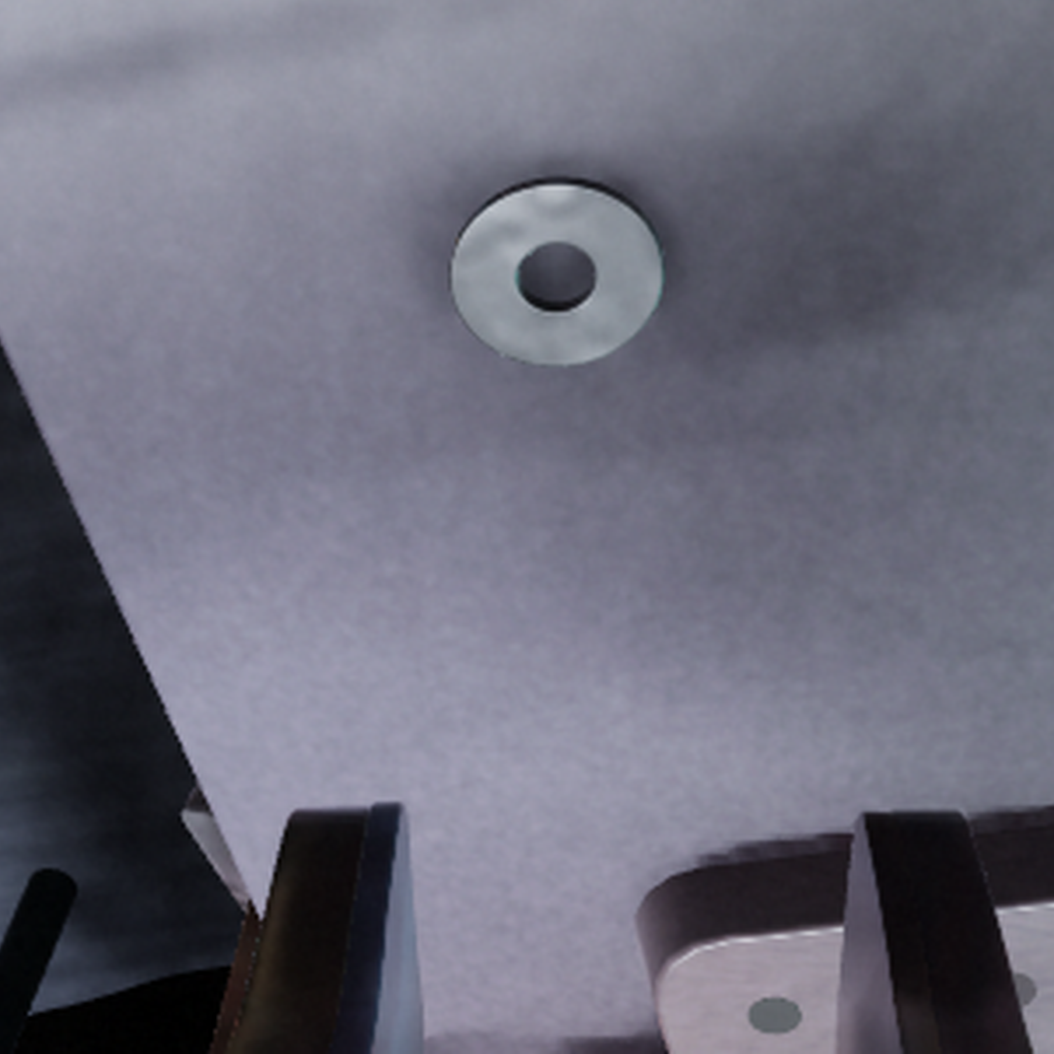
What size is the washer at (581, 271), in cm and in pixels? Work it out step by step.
Actual span ≈ 2.0 cm
Edges: (449, 271), (665, 271)
Span in pixels = 665 − 449 = 216 px
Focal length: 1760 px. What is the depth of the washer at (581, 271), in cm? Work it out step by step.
Distance from the camera = focal length × actual span ÷ span in pixels = 1760 × 2.0 ÷ 216 = 16.3 cm
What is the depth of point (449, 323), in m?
0.17
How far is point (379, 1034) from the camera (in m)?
0.09
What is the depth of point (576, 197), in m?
0.16
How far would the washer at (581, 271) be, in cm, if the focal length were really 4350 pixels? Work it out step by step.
Distance from the camera = focal length × actual span ÷ span in pixels = 4350 × 2.0 ÷ 216 = 40.3 cm
